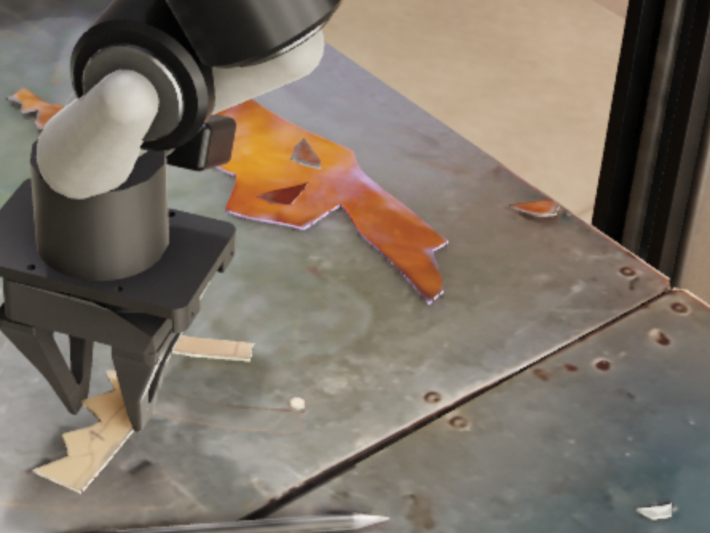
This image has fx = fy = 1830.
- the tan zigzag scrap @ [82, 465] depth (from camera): 81.4 cm
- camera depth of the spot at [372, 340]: 93.1 cm
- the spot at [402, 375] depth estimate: 91.1 cm
